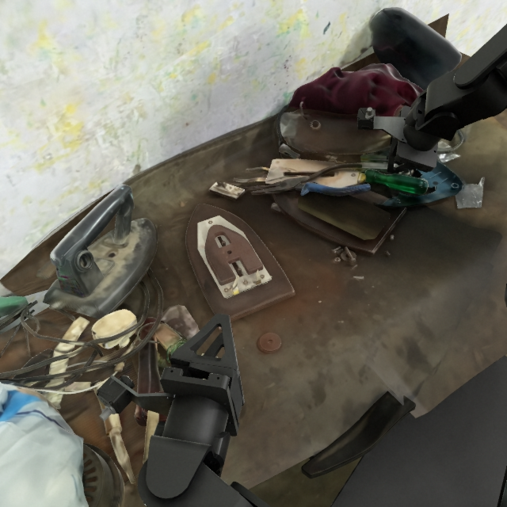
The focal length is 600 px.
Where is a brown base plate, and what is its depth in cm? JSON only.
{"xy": [245, 303], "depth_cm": 87.9}
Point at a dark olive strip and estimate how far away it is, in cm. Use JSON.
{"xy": [348, 217], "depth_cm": 96.4}
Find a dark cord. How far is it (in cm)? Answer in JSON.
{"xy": [51, 388], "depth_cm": 76.1}
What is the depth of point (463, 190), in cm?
100.6
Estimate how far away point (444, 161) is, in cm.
106.1
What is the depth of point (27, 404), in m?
0.70
